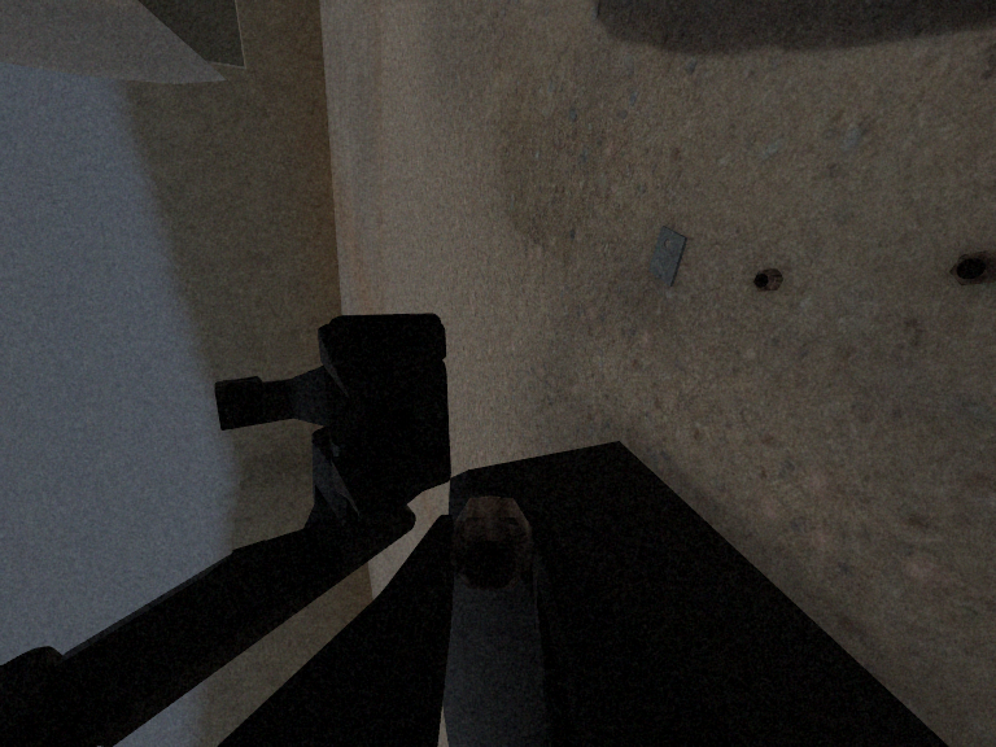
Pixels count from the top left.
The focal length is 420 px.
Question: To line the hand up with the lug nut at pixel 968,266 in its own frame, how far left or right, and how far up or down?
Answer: Go 30.0 cm to the right and 3.0 cm up.

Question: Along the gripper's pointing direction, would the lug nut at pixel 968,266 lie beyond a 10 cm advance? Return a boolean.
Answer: true

